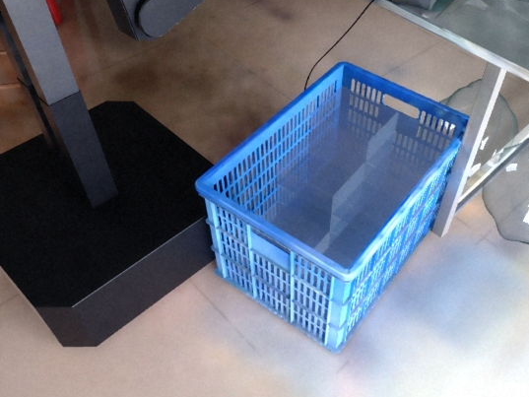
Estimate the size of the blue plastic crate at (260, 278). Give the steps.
True span ≈ 77.3 cm
Edge pixels: (246, 295), (402, 85)
Apparent span = √((402 - 246)² + (295 - 85)²) = 262 px
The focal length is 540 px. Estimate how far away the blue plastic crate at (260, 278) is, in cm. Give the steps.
Distance = focal length · true span / apparent span = 540 · 77.3 / 262 = 159.3 cm
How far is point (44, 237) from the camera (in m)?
1.404
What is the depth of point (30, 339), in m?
1.486
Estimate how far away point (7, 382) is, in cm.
140.8
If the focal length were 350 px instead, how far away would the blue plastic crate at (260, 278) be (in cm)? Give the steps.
Distance = focal length · true span / apparent span = 350 · 77.3 / 262 = 103.3 cm
